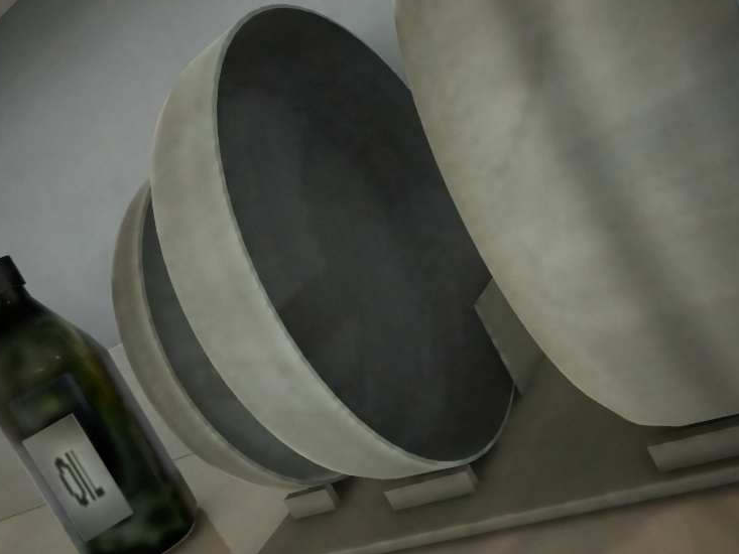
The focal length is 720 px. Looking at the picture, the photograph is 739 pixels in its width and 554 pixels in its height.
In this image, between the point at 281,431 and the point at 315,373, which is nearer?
the point at 315,373

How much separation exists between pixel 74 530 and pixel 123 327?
0.245m

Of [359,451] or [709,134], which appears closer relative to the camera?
[709,134]

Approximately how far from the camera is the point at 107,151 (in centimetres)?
75.7

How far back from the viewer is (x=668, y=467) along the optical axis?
0.329m

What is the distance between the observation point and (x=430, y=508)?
0.411 metres

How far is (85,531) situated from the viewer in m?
0.569

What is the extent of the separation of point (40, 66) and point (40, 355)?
13.68 inches

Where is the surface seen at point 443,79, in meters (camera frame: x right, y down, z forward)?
(0.025, -0.068, 0.246)

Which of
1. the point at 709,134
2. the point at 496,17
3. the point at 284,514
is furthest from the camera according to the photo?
the point at 284,514

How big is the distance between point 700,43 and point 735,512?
19.7 centimetres

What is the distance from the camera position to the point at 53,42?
733 mm

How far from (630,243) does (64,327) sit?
49.3 cm

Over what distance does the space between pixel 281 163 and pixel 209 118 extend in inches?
5.73

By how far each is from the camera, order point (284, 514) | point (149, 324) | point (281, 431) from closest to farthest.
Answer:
1. point (281, 431)
2. point (149, 324)
3. point (284, 514)

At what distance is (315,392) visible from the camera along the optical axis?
0.328 meters

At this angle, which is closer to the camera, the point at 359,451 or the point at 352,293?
the point at 359,451

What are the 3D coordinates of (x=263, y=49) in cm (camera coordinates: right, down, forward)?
(-6.9, -14.9, 47.1)

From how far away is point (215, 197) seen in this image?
0.322m

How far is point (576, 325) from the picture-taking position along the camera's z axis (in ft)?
0.823

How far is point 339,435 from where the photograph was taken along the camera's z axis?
347mm

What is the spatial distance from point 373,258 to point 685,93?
0.338m

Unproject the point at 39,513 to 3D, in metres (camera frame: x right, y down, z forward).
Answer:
(-0.446, 0.320, 0.969)
